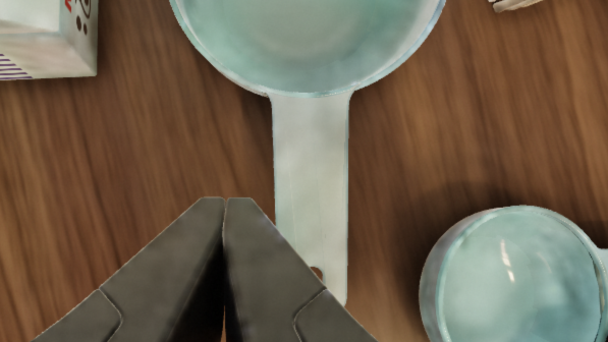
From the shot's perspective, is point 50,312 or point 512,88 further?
point 512,88

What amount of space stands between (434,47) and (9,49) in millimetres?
156

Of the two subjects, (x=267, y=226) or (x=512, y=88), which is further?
(x=512, y=88)

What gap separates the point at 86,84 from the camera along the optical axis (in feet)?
0.814

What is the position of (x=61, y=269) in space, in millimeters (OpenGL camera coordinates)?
(-89, -36, -240)

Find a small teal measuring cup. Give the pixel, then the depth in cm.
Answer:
[529,333], 24.3 cm

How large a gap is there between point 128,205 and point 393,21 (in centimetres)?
11.9

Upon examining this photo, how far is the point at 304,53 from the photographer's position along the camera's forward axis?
252mm

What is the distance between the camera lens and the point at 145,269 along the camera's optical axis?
0.263 feet

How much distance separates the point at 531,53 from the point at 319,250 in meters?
0.123

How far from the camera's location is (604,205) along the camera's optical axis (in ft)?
0.841

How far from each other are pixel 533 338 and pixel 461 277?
0.031 metres

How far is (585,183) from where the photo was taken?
257 millimetres

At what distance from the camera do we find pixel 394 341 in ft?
0.804

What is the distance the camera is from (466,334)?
24.2cm

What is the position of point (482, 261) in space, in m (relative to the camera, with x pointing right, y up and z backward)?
(0.064, -0.032, -0.246)

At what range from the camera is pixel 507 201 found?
0.833 ft

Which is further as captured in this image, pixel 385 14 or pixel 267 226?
pixel 385 14
